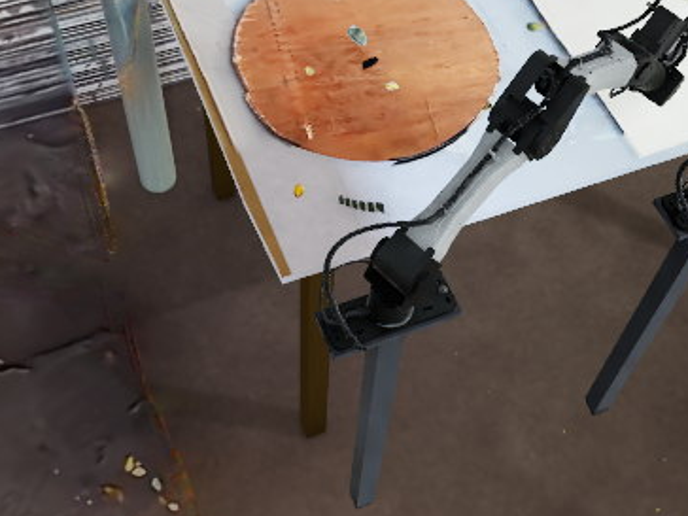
need distance the round copper-orange disk near column 452, row 57 to the point at column 683, row 6
1.6 ft.
Is the point at column 465, row 188 further away from the camera than the point at column 683, row 6? (yes/no)
No.
Given the point at column 615, row 61 and the round copper-orange disk near column 452, row 57, return the one farther from the camera.
The round copper-orange disk near column 452, row 57.
